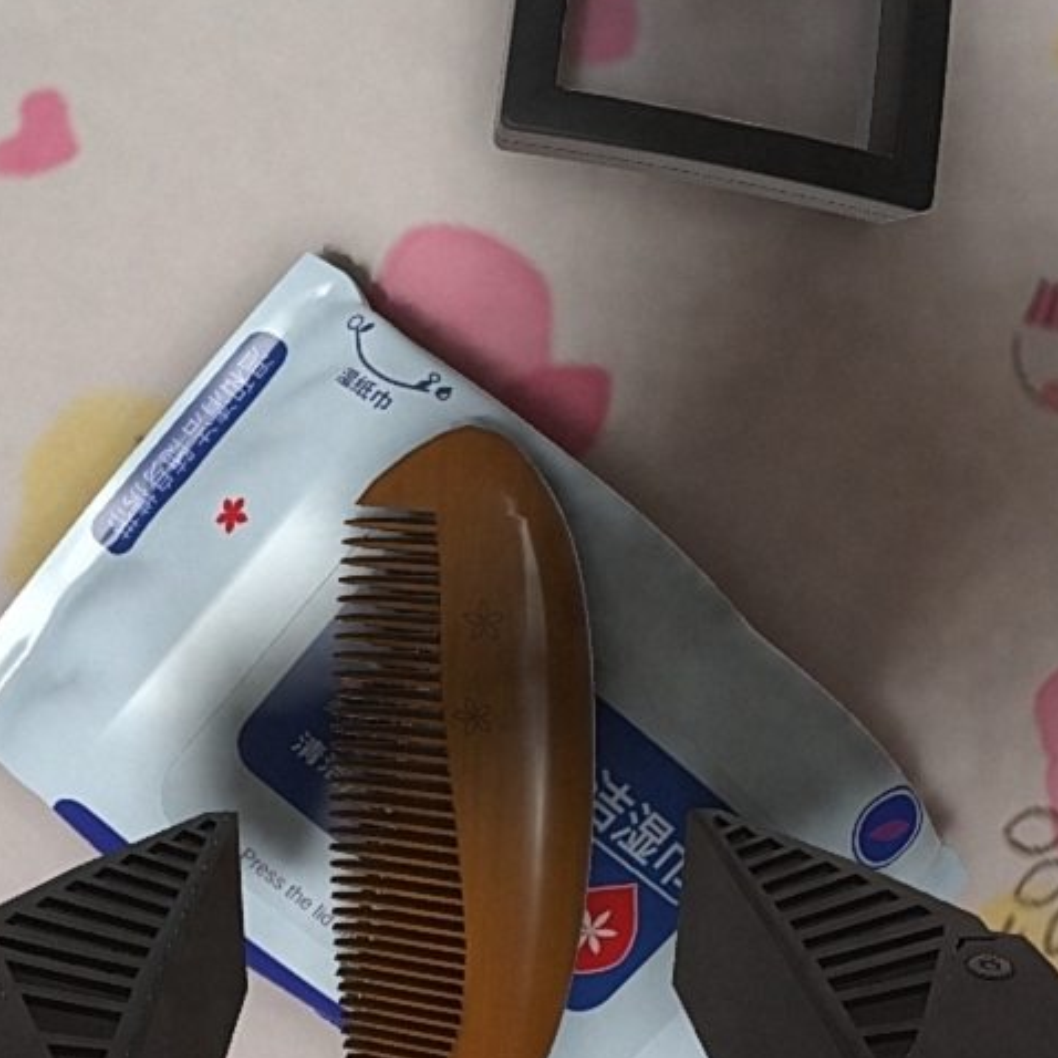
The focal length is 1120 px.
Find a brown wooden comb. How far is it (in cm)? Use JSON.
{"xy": [507, 817], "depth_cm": 16.5}
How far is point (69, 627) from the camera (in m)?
0.18
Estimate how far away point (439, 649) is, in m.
0.16
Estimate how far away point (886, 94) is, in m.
0.15
